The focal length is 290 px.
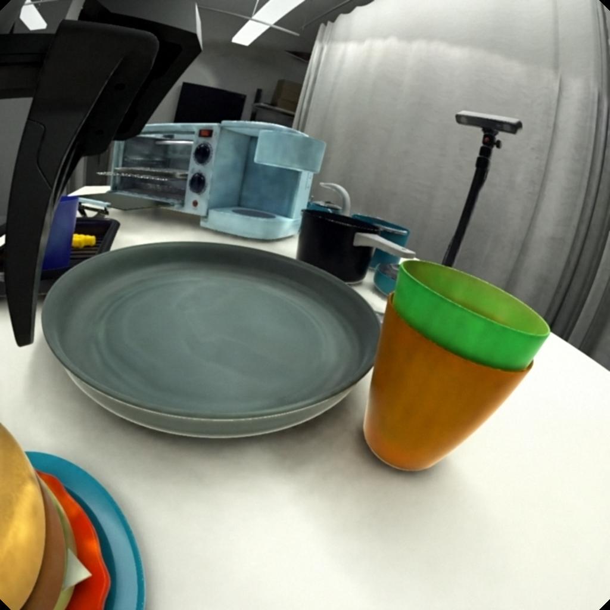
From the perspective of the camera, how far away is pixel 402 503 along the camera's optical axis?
0.11m

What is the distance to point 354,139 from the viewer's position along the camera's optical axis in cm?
152.2

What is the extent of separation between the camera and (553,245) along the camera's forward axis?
660mm

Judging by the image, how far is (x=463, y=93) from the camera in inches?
35.76

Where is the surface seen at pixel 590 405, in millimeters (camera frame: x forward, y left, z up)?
(213, -339, -120)

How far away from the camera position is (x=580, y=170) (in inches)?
20.82

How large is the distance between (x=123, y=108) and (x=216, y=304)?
198mm

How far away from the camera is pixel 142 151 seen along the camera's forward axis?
1.926 feet

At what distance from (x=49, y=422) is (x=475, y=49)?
5.304 ft

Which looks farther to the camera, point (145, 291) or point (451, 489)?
point (145, 291)

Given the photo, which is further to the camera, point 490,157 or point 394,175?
point 394,175

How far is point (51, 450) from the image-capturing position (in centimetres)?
8.9

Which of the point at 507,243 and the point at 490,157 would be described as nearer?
the point at 490,157

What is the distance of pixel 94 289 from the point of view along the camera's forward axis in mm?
206

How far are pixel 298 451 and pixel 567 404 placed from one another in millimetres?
297

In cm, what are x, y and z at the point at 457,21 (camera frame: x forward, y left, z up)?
(78.4, -73.6, 136.7)

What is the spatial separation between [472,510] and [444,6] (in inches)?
72.92

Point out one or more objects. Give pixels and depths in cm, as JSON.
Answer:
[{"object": "orange cup", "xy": [400, 414], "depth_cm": 11.7}, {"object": "grey round pan", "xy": [189, 302], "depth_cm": 24.2}, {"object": "light blue toaster oven", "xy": [260, 186], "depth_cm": 56.8}, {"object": "black pot", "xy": [347, 249], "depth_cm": 36.0}]
